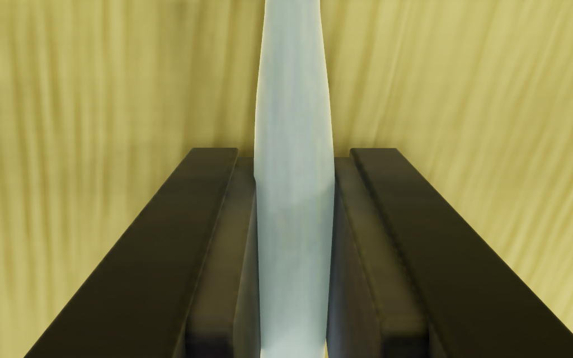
- Please tell me the depth of the surface at (15, 187) as seen from the camera. (Unit: centimetres) A rough figure will do.
- About 8 cm.
- Along the viewing direction, how far away is the surface at (134, 136)? (Unit: centimetres) A rough figure will do.
- About 8 cm.
- Camera distance of the surface at (276, 98)? (Unit: centimetres) A rough figure will do.
- About 5 cm.
- Find the distance between the surface at (491, 216) and the camera. (Unit: centimetres) A rough figure will do.
- About 9 cm.
- Check whether the distance from the camera to the surface at (64, 197) is below 3 cm. Return a boolean.
- False
- From the camera, how far is the surface at (0, 183)? (Unit: centimetres) A rough figure will do.
- About 8 cm.
